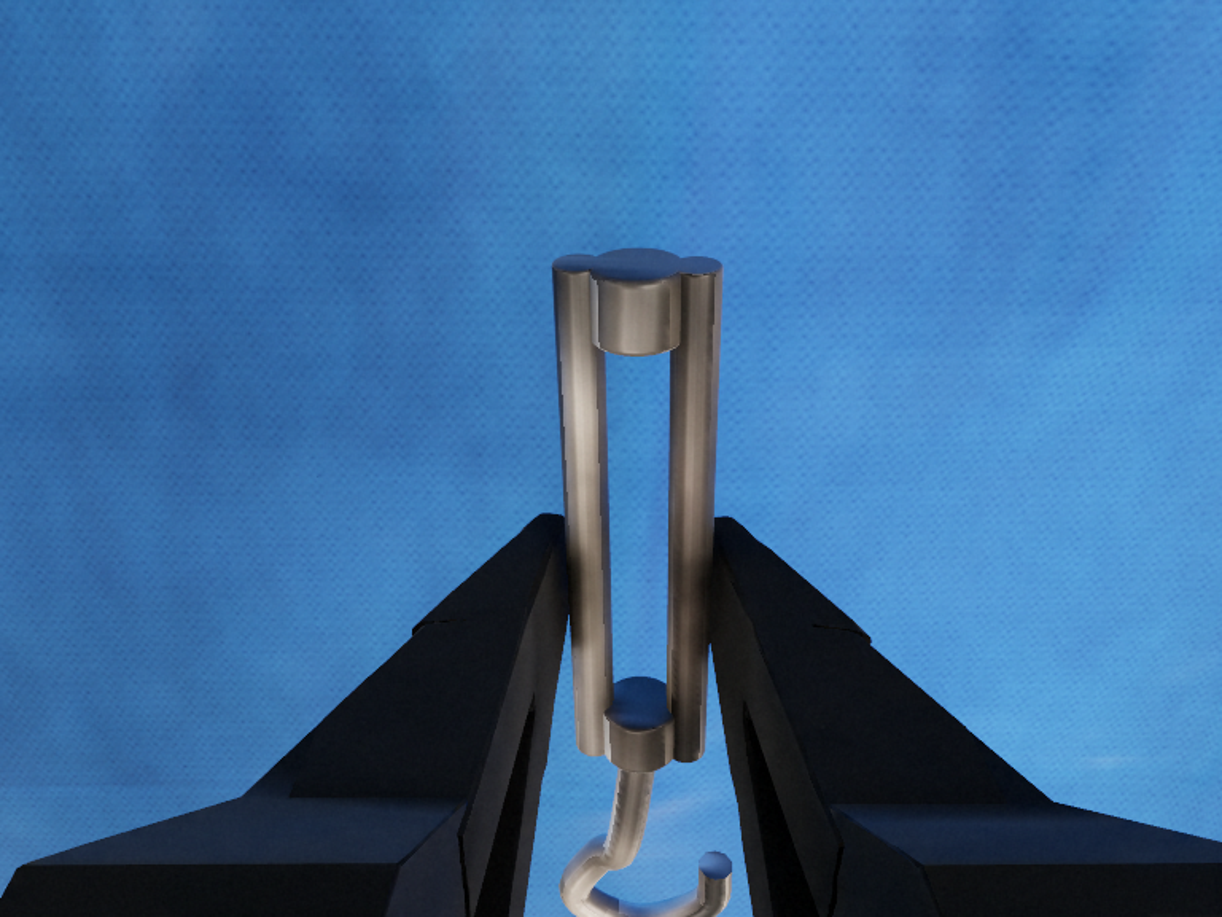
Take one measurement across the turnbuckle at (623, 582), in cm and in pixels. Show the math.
Physical size ≈ 1.7 cm
Edge pixels: (568, 583), (711, 581)
Size in pixels = √((711 - 568)² + (583 - 581)²) = 143 px
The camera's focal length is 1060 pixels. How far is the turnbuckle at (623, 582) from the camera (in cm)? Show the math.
Depth = focal length × physical size / size in pixels = 1060 × 1.7 / 143 = 12.6 cm
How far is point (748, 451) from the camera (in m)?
0.191
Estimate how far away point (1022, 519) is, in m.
0.199
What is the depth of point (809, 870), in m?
0.091
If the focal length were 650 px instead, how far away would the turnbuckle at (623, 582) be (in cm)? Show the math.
Depth = focal length × physical size / size in pixels = 650 × 1.7 / 143 = 7.7 cm
